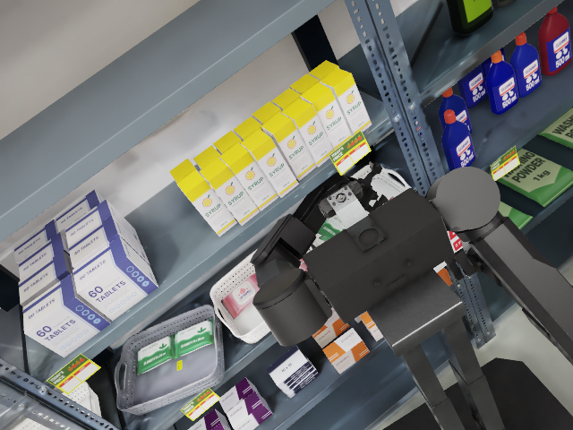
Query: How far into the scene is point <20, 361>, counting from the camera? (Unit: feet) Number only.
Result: 4.3
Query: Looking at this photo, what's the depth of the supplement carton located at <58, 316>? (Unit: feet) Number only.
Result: 3.8
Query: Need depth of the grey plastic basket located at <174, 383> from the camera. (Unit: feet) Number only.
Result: 5.0
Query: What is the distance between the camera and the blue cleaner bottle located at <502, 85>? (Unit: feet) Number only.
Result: 5.4
